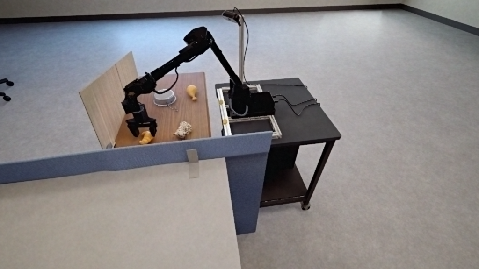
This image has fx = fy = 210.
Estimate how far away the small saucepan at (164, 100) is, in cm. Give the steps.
True size ≈ 9.1 cm
Edge pixels: (154, 102), (175, 100)
Apparent size = √((175 - 154)² + (102 - 100)²) = 21 px
Depth = focal length × true size / apparent size = 210 × 9.1 / 21 = 91.0 cm
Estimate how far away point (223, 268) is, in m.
0.469
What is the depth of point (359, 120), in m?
2.006
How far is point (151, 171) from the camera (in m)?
0.662
